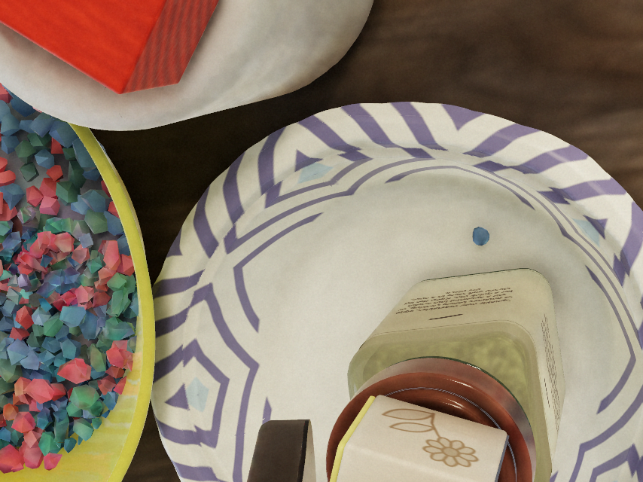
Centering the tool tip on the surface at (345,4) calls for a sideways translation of 4.0 centimetres to the left.
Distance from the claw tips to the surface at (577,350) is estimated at 16.6 centimetres.
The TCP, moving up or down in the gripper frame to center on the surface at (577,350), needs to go 4.5 centimetres down.
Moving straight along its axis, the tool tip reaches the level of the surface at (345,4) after 14.4 centimetres.
